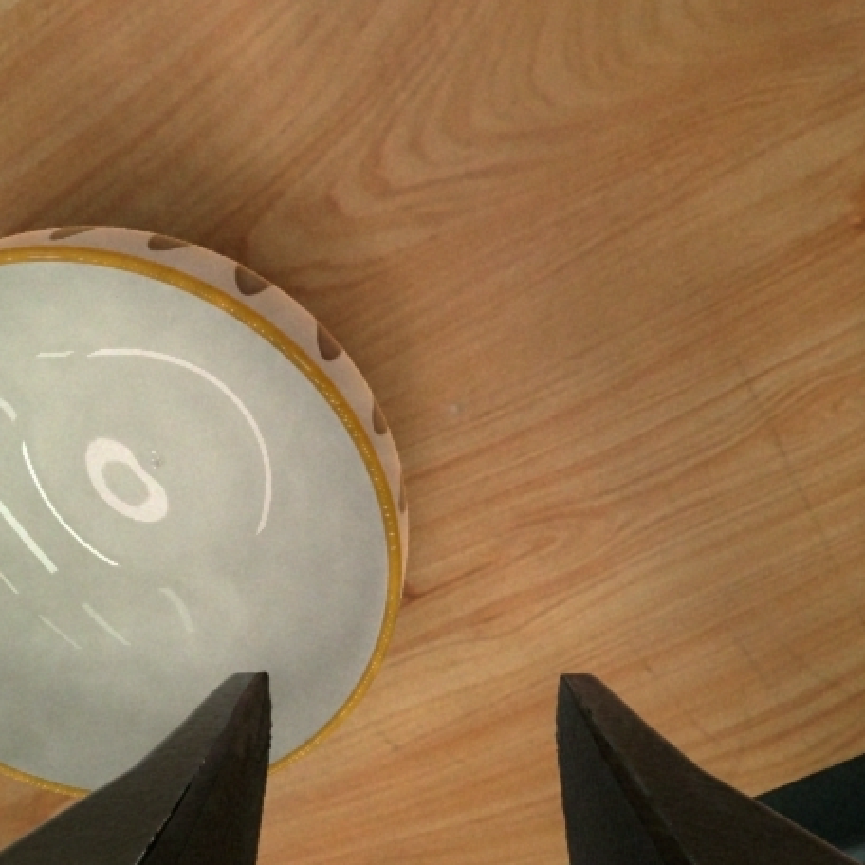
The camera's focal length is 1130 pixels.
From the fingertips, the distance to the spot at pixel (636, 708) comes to 13.7 cm.
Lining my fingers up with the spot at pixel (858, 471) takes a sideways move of 9.4 cm to the right.
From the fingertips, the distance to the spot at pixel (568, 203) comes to 11.0 cm.
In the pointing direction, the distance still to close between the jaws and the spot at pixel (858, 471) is 7.9 cm.
